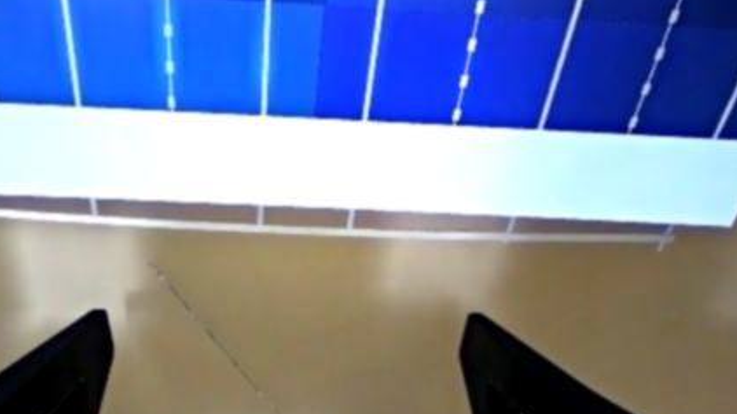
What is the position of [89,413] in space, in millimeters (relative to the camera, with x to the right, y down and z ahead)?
(-59, 43, 95)

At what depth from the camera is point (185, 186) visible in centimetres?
9.3

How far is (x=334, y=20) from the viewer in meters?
0.083

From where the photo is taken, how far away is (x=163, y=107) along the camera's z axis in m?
0.085

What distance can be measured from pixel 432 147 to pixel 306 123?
0.026 metres

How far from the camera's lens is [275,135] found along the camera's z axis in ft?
0.298

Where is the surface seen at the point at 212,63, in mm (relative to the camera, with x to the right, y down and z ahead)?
(-30, -27, 83)

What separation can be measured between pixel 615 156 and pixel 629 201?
0.041ft

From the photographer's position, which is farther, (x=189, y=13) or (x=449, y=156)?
(x=449, y=156)

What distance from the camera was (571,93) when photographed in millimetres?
98

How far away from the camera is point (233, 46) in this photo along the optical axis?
0.269 feet

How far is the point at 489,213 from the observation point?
0.355ft

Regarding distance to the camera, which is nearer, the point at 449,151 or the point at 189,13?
the point at 189,13

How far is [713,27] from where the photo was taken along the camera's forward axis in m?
0.096

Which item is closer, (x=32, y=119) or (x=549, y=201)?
(x=32, y=119)

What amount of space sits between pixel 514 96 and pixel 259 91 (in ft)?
0.164
